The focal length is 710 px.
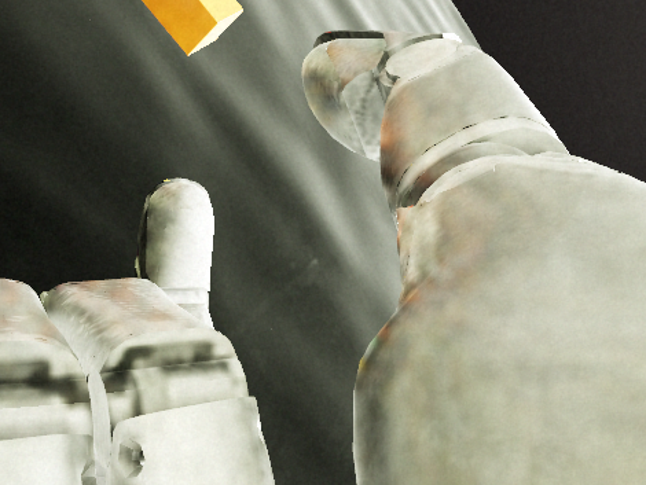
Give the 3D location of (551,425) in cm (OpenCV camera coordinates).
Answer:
(1.5, 1.2, 4.5)

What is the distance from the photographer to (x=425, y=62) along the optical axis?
0.339ft

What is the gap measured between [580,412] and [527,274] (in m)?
0.013

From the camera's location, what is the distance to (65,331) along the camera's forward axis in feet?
0.273

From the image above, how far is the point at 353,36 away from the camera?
12.1cm

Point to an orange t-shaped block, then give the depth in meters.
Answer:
(198, 8), 0.156 meters

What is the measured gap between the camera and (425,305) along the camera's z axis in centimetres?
5.6

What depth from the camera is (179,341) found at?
0.072 meters

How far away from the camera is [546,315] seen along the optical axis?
5.1 centimetres

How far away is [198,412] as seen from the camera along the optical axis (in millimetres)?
65

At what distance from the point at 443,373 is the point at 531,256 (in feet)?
0.043

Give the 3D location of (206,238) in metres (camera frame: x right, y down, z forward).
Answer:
(-0.024, 0.000, 0.147)

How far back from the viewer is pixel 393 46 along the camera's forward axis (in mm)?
109

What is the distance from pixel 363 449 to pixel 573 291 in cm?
2.0
